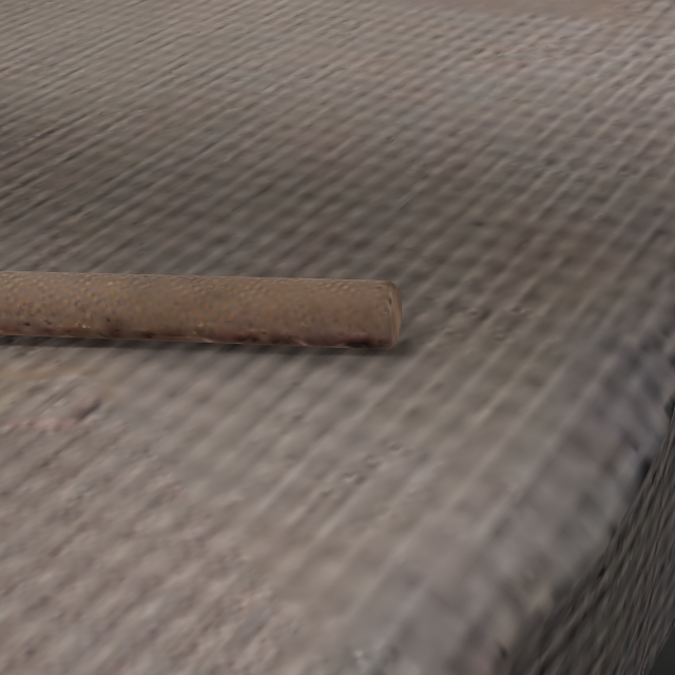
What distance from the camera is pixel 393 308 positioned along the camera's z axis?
302mm

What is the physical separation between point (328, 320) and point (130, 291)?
0.048m

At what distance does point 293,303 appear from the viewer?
0.303 metres

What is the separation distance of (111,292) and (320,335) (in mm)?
51

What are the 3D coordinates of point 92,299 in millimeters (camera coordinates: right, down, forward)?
(-57, -9, 316)

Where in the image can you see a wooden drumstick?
(302, 317)

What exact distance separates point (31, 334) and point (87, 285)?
0.021 meters

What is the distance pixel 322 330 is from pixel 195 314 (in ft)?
0.098

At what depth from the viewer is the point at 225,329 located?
0.309 m

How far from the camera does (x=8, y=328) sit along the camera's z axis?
1.065ft

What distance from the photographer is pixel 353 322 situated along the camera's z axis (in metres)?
0.299

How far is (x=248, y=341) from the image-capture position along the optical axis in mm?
310

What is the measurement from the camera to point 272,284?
12.10 inches

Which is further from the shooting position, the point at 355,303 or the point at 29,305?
the point at 29,305

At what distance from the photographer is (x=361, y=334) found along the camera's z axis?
300mm

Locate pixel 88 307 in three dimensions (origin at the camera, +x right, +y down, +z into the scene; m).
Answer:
(-0.058, -0.007, 0.316)
